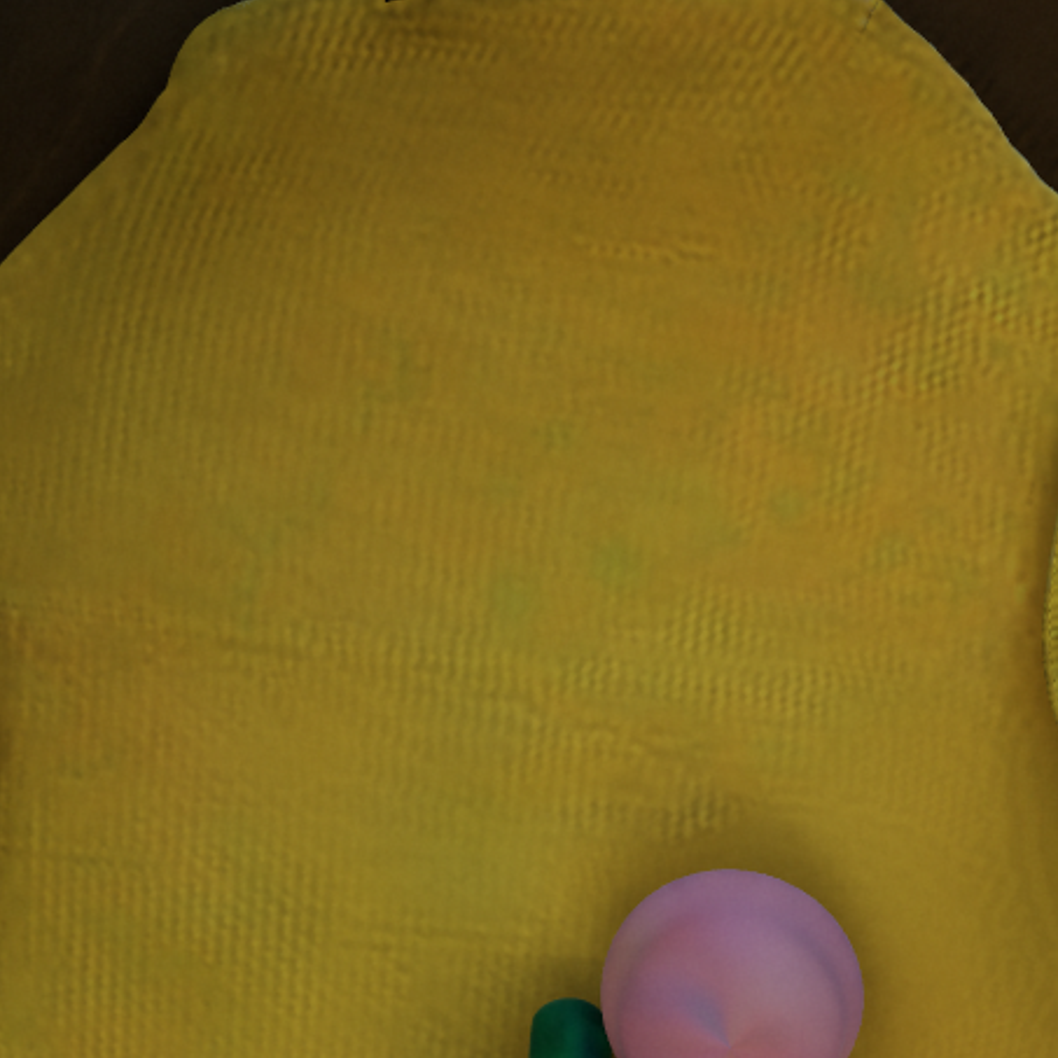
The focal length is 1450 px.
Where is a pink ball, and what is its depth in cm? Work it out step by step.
Position in the image: (680, 1003)
Endpoints: (614, 1055), (847, 938)
Size in pixels = sqrt((847 - 614)^2 + (1055 - 938)^2) = 261 px
Physical size ≈ 4.1 cm
Depth = focal length * physical size / size in pixels = 1450 * 4.1 / 261 = 22.8 cm
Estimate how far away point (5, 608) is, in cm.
26.0
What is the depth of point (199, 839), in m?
0.26
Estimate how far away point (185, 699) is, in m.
0.26
